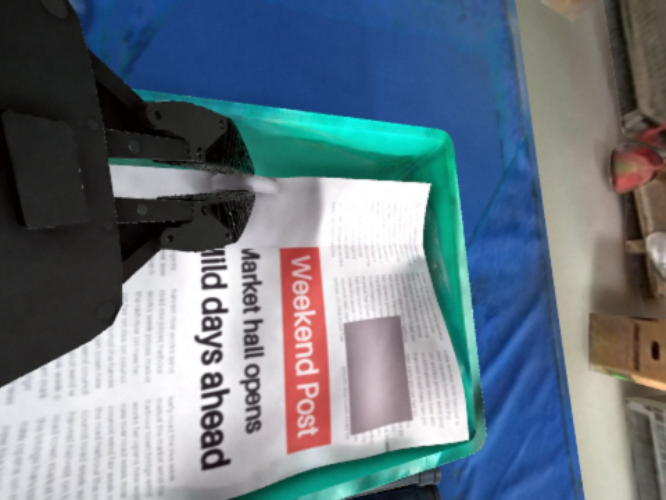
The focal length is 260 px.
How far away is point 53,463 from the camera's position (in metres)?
0.17

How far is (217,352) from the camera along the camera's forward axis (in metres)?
0.20

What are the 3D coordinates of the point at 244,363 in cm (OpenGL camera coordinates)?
(-6.4, -8.5, -19.8)

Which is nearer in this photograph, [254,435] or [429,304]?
[254,435]

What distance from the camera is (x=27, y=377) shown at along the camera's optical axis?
0.17 m

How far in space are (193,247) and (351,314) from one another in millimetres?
142

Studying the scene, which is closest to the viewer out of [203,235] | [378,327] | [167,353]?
[203,235]

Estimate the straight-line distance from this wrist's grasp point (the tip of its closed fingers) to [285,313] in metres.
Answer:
0.10

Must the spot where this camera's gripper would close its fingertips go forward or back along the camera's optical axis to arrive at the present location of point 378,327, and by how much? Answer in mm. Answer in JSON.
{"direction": "forward", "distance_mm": 36}

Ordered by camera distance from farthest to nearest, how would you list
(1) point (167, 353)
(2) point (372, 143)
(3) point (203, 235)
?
(2) point (372, 143)
(1) point (167, 353)
(3) point (203, 235)

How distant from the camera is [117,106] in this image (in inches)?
3.63

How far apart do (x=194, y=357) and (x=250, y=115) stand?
0.19 meters

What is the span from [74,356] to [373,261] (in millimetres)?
222

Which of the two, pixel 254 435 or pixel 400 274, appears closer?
pixel 254 435

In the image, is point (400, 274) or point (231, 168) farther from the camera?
point (400, 274)

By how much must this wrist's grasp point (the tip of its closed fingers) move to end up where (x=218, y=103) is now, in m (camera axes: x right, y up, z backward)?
(-0.026, 0.065, -0.011)

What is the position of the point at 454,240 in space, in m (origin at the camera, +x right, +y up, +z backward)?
(0.120, 0.009, -0.246)

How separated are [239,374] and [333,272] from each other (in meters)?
0.10

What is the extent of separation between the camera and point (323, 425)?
0.675 ft

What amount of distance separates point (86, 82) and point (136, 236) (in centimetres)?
5.6

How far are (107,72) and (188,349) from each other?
16.8 centimetres

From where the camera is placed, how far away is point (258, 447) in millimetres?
194

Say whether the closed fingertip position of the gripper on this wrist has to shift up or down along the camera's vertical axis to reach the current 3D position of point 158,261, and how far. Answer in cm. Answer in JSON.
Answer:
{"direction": "down", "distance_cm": 5.6}

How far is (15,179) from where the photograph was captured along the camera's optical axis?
0.05 meters

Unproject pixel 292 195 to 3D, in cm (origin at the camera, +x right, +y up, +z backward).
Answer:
(-3.1, 4.4, -21.0)

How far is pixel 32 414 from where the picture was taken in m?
0.17

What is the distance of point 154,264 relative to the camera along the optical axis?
0.20m
